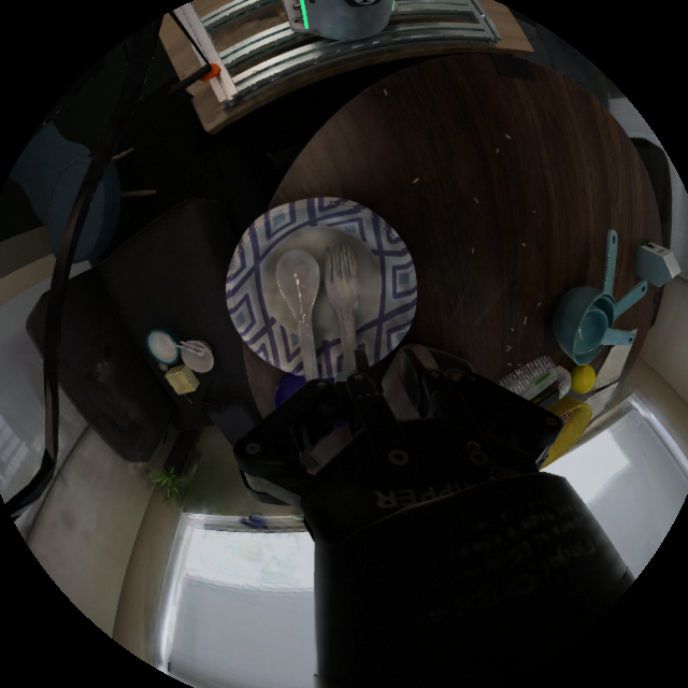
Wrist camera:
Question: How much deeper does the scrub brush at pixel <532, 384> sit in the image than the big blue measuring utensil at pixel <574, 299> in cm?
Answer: 6.7 centimetres behind.

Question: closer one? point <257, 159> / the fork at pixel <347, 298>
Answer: The closer one is the fork at pixel <347, 298>.

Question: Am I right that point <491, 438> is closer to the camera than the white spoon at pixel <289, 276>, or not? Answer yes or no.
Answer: Yes.

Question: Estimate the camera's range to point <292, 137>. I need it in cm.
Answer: It's 83.2 centimetres away.

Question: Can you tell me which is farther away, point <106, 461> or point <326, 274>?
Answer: Probably point <106, 461>.

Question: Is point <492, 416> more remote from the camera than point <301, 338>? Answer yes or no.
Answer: No.

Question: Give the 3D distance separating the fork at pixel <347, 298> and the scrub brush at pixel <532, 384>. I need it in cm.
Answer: approx 26.0 centimetres

